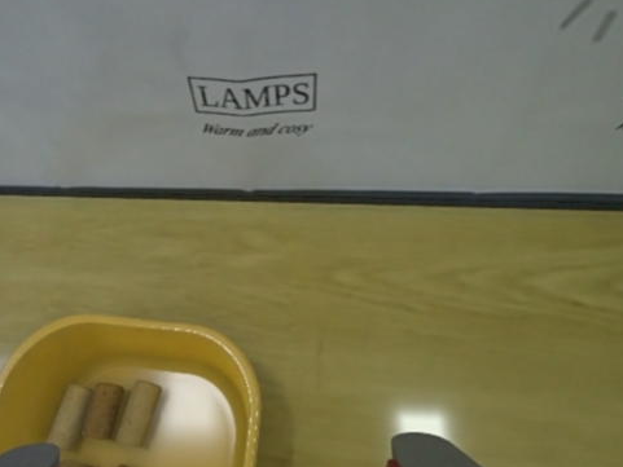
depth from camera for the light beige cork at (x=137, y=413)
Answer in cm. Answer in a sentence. In this image, the depth of the light beige cork at (x=137, y=413) is roughly 29.5 centimeters.
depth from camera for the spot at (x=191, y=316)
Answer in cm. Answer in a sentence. Seen from the camera, the spot at (x=191, y=316) lies at a depth of 35.1 centimeters.
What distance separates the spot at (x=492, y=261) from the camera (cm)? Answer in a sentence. The camera is separated from the spot at (x=492, y=261) by 38.1 centimeters.
